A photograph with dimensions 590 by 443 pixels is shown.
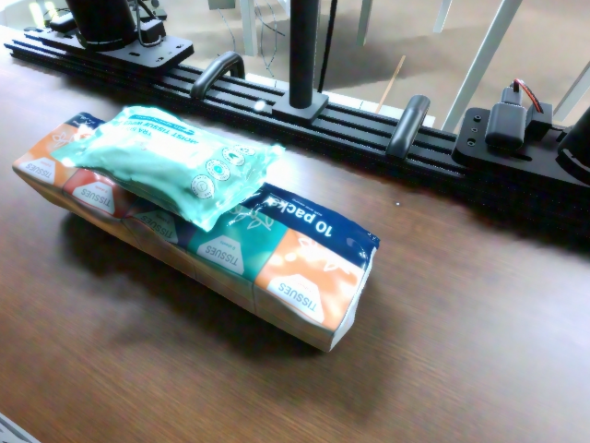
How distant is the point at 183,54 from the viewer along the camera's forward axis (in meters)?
0.372

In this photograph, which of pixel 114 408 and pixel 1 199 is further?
pixel 1 199

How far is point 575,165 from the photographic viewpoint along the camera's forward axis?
240 mm

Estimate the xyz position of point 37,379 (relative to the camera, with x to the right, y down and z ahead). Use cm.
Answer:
(-16.3, 10.0, 19.3)

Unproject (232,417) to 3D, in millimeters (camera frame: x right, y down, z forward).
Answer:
(-36, 114, 184)

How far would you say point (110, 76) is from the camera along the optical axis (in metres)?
0.391

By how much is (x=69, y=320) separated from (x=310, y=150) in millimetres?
251

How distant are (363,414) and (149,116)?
223 mm

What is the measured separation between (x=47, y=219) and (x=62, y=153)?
0.118 m

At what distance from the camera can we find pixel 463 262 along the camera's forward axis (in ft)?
0.830

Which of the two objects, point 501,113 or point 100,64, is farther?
point 100,64

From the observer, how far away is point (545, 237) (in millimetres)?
269

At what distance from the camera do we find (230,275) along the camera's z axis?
18.9 centimetres

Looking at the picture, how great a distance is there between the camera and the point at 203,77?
35.5 centimetres

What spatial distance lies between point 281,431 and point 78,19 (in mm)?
441

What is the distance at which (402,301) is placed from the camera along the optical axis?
232mm

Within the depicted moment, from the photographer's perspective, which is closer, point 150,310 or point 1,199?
point 150,310
